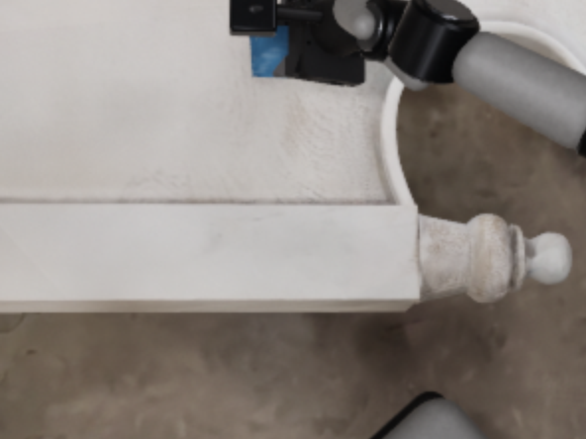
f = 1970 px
The range from the camera to point <347, 82> is 6 feet.
Between point <503, 50> and point <531, 34>, the one that lies farther from the camera is point <531, 34>.
From the camera's viewpoint, the farther of point <216, 325> and point <325, 204> is point <216, 325>.
From the lens, point <46, 74> is about 6 feet away.
The depth of point <309, 93> is 6 feet.
The distance separating point <503, 50> and point <531, 34> is roughly 1 foot.
